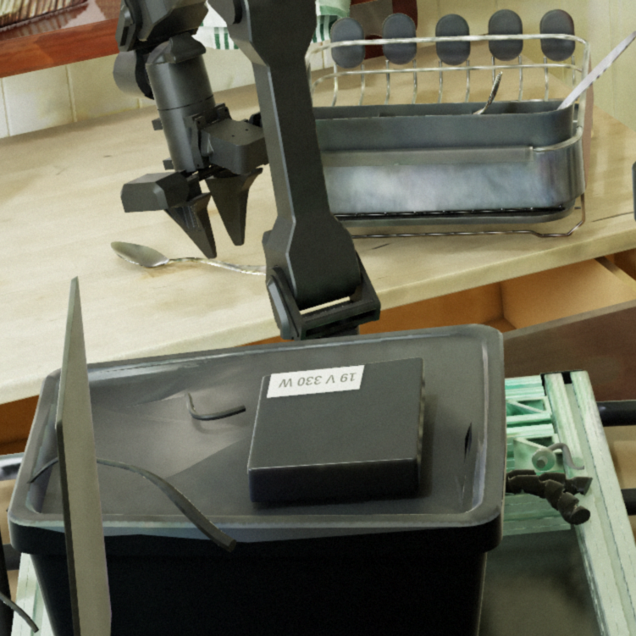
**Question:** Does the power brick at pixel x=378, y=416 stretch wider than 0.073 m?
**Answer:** yes

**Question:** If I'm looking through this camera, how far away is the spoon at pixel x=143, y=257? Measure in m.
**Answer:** Its depth is about 3.03 m.

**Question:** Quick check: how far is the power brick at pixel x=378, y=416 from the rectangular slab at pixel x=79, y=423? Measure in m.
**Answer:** approx 0.32 m

